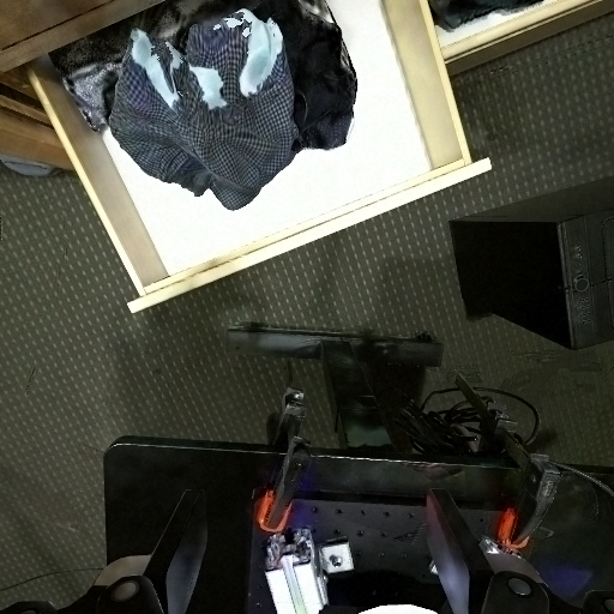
Operator: what is distance of the dark checked cloth at pixel (247,120) to the camera
(A) 31.4 cm (B) 63.2 cm (C) 15.6 cm (D) 127.2 cm
Robot: B
Operator: Distance, the black box at pixel (558,292) to the dark checked cloth at pixel (247,120)?
(A) 61.5 cm (B) 125.1 cm
Robot: A
Operator: how far is pixel (12,535) from pixel (43,70) in real life
(A) 142.3 cm (B) 37.1 cm (C) 278.7 cm (D) 72.6 cm
Robot: A
Operator: Find the distance between the black box at pixel (558,292) and the camera.
(A) 68.5 cm (B) 135.9 cm
Robot: A
Operator: Less than 90 cm between the lens and pixel (43,70)?
(A) No (B) Yes
Robot: B
Operator: What's the length of the vector from pixel (43,169) to pixel (437,151)?
(A) 18.6 cm (B) 95.8 cm (C) 55.4 cm (D) 32.1 cm
Robot: B
